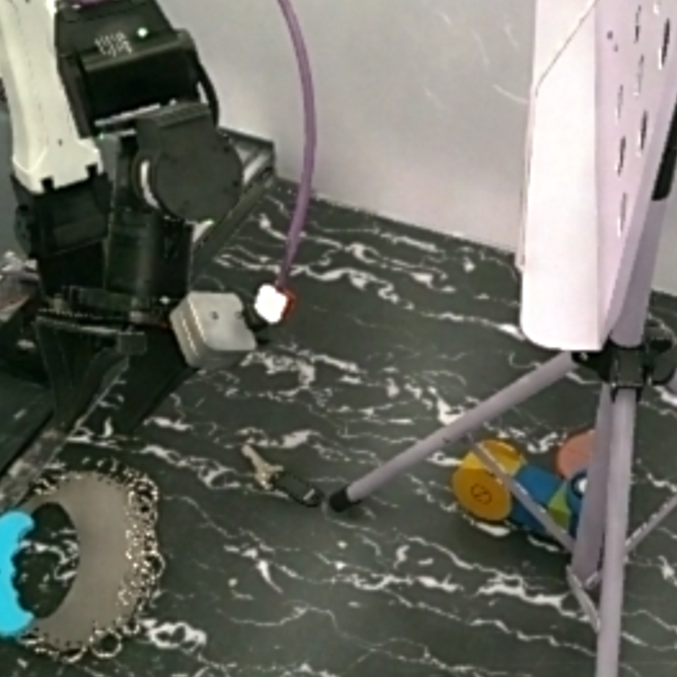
distance from camera to the spot at x=209, y=217?
Close to 886 millimeters.
What distance separates the ring-edged oval disc @ x=99, y=606 from the camera?
Somewhere near 1069 millimeters.
Tell me the distance from the camera to the pale music stand @ x=559, y=261.
The camera is 688 millimeters from the pale music stand @ x=559, y=261.
Which one is more in the foreground, the spot at x=570, y=364 or the spot at x=328, y=312?
the spot at x=570, y=364
